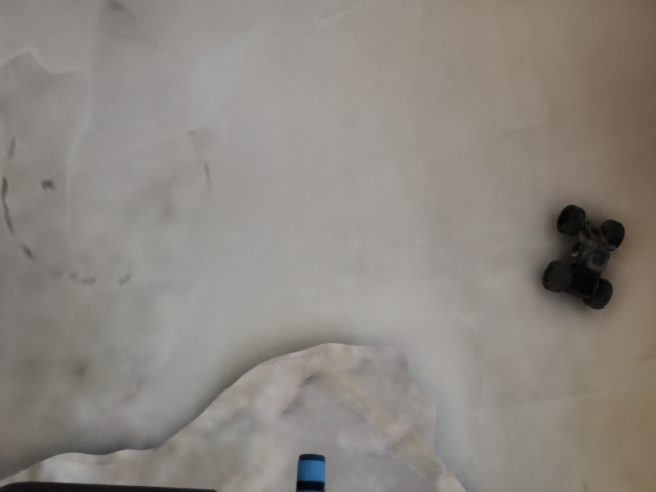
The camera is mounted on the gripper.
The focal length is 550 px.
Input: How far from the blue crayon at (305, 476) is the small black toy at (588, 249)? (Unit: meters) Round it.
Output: 0.15 metres.
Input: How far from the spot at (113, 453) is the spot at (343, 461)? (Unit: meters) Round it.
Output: 0.08 metres.
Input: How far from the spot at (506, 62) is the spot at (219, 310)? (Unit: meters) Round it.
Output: 0.17 metres.
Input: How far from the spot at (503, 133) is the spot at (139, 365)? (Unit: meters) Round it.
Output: 0.18 metres.
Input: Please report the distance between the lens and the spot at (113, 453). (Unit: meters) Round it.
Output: 0.19 metres.
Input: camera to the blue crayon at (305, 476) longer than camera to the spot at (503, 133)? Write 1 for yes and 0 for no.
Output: 0
